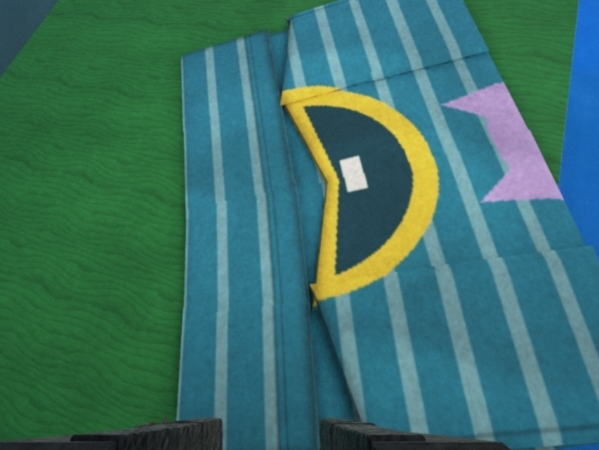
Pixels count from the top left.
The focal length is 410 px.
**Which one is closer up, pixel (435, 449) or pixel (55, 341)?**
pixel (435, 449)

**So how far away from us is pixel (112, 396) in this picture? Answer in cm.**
22.7 cm

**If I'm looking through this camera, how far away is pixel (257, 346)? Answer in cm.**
21.3 cm

